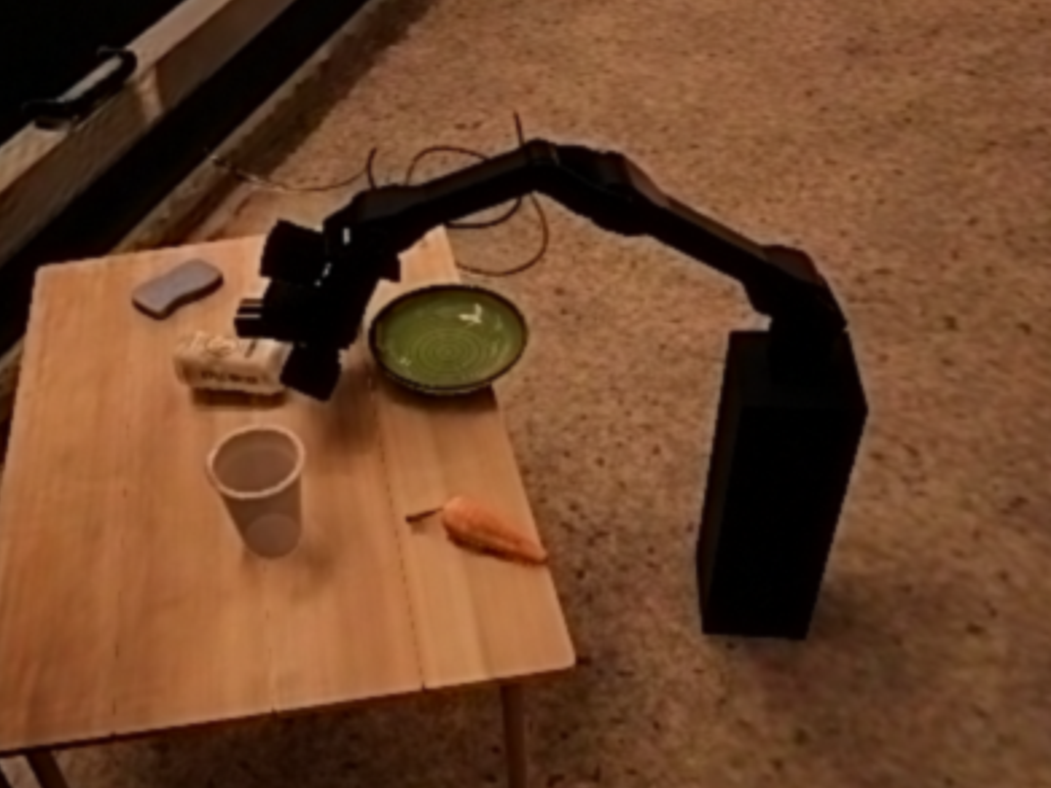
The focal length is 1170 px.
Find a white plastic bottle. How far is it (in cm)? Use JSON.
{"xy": [211, 369], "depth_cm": 141.9}
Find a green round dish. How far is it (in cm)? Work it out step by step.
Pixel: (482, 321)
Opposite edges: (368, 337), (526, 337)
Apparent size = 526 - 368 = 158 px
Physical size ≈ 19.6 cm
Depth = focal length · physical size / apparent size = 1170 · 19.6 / 158 = 145.1 cm
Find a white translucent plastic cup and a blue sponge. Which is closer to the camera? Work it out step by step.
White translucent plastic cup: at (254, 455), depth ≈ 125.3 cm
Blue sponge: at (186, 283), depth ≈ 161.3 cm
Depths: 125.3 < 161.3
Answer: white translucent plastic cup
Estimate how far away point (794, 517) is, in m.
1.48
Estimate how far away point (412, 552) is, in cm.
124.7
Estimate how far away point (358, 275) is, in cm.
126.5
